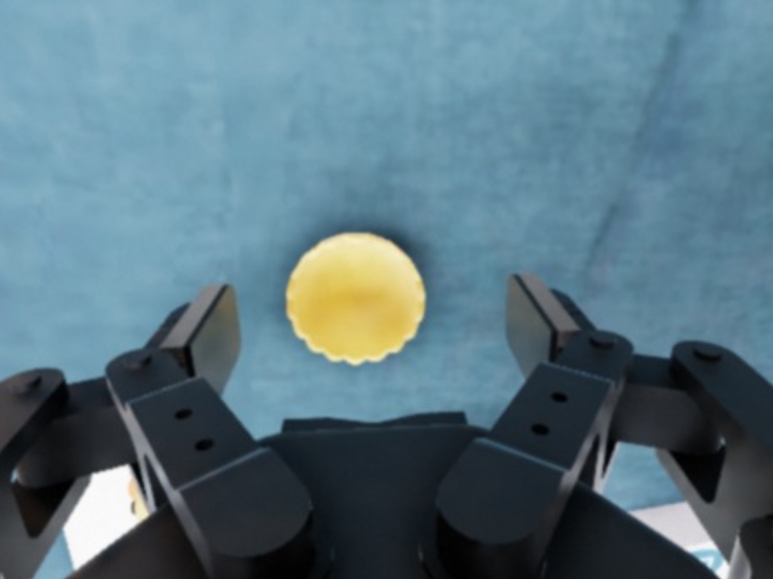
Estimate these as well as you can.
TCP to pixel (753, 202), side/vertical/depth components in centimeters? 13.8 centimetres to the right; 1.9 centimetres up; 4.0 centimetres forward.
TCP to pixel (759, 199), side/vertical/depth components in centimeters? 14.0 centimetres to the right; 2.0 centimetres up; 4.0 centimetres forward.
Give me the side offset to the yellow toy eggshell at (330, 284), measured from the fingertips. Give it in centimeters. 1.5 centimetres to the left.
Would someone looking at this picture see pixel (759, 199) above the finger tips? Yes.
